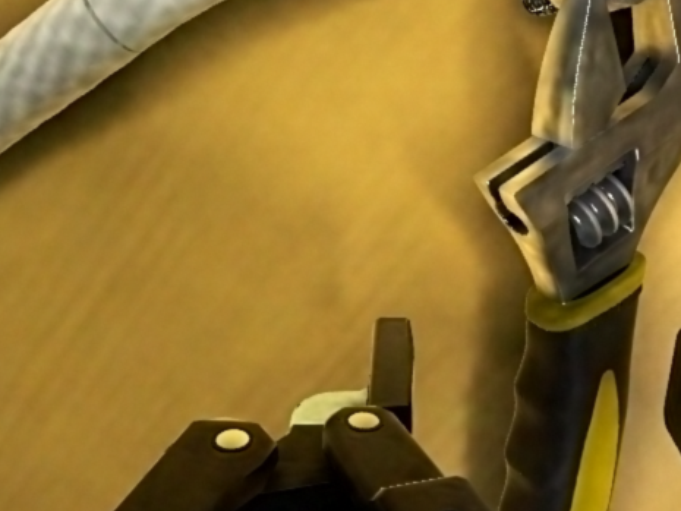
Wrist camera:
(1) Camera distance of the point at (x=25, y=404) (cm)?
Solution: 21.5 cm
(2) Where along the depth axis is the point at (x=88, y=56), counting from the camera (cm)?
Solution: 15.8 cm
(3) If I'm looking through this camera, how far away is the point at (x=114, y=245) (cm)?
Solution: 19.7 cm
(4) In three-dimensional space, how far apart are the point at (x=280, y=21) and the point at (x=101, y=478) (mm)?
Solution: 128 mm
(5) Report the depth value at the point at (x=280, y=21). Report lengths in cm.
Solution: 17.6 cm
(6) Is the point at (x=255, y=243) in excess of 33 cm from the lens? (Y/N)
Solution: N
